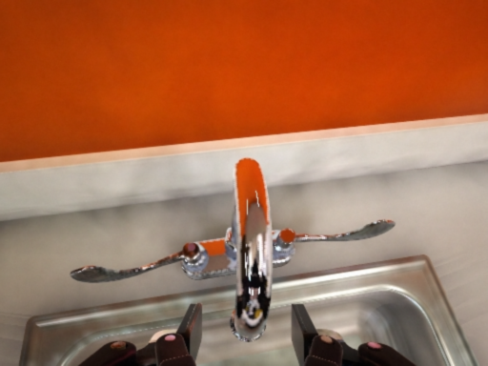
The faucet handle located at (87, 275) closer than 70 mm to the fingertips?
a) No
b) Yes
a
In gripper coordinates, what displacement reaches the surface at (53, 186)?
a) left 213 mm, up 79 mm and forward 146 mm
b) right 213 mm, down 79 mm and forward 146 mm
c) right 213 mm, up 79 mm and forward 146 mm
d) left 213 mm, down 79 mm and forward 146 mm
a
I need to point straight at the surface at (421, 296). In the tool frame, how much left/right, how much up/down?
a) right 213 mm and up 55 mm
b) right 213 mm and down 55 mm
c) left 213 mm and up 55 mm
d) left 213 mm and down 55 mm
b
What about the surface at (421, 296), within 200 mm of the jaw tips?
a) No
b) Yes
a
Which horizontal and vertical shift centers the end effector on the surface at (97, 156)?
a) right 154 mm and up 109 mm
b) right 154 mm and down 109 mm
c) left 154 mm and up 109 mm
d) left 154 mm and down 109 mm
c
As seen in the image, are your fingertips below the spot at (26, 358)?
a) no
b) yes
a
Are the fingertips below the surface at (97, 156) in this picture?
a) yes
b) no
a
